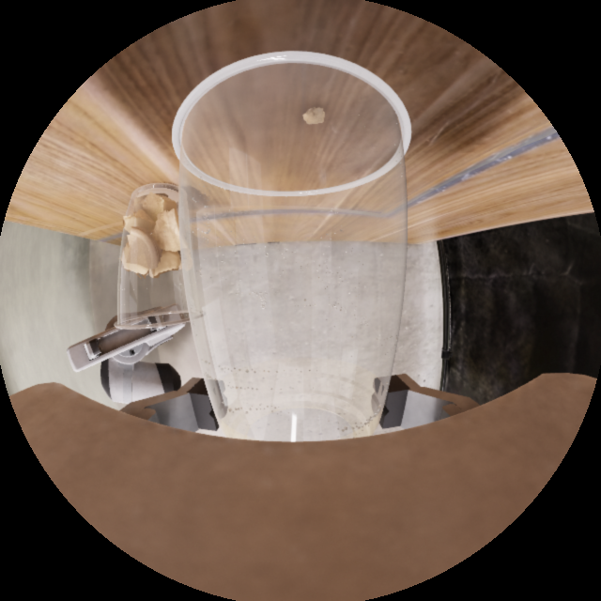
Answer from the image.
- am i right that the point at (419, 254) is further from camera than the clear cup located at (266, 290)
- yes
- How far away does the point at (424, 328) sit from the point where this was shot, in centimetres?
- approximately 58 cm
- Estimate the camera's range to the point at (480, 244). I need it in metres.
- approximately 0.36 m
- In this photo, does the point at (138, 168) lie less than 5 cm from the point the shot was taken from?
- no
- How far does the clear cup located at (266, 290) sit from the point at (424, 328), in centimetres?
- approximately 68 cm
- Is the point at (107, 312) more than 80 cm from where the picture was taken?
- no
